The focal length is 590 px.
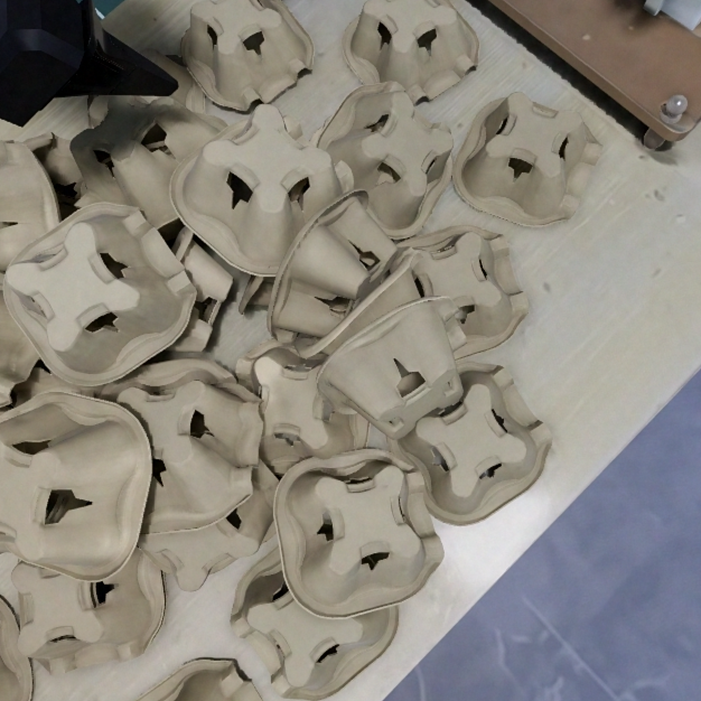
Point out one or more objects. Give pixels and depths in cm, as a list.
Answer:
- loose pulp cup carrier (414, 552): 37.3 cm
- beige pulp cup carrier (256, 78): 51.7 cm

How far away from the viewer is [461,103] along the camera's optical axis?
1.663 ft

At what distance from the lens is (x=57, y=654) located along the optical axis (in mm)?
430

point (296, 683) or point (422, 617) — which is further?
point (422, 617)

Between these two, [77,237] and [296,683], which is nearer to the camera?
[77,237]

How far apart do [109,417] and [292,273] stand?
0.466ft

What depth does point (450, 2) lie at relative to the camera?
52.2 cm

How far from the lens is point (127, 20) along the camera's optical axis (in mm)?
566

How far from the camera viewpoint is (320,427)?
1.378ft

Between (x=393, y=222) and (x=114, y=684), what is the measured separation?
40.7 cm

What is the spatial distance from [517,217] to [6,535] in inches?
16.46

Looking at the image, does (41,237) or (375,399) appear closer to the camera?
(375,399)

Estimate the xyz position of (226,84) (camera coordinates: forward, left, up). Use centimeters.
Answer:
(51.1, 10.6, 22.9)

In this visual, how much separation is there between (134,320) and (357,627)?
0.245 meters

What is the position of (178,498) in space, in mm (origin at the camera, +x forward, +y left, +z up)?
(376, 107, -93)

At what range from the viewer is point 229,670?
431mm

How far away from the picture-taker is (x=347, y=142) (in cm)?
43.1

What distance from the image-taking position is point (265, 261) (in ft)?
1.262
